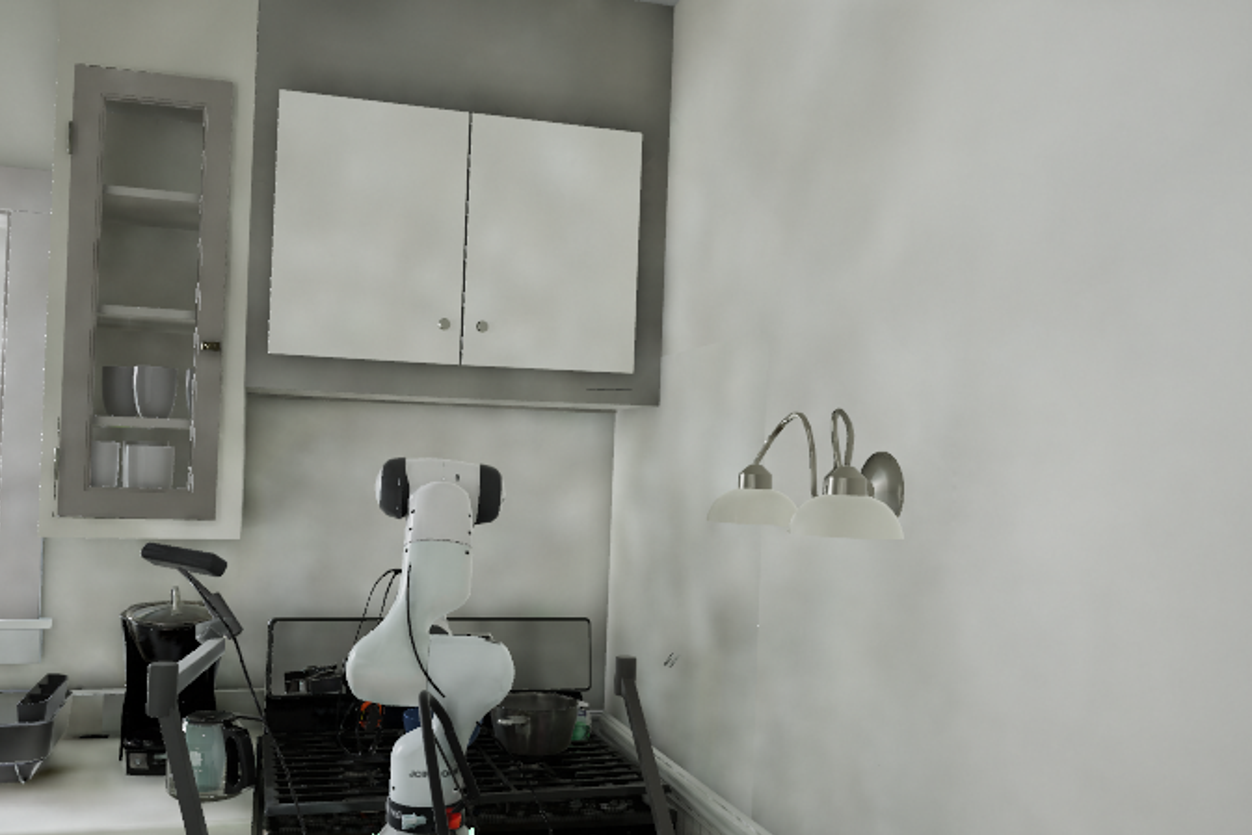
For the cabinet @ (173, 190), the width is 1.0 feet.
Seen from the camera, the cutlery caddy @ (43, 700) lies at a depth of 7.1 feet.
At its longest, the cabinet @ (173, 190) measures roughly 2.9 feet.
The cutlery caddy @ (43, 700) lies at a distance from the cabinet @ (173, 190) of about 3.4 feet.
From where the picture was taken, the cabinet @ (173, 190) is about 7.2 feet away.
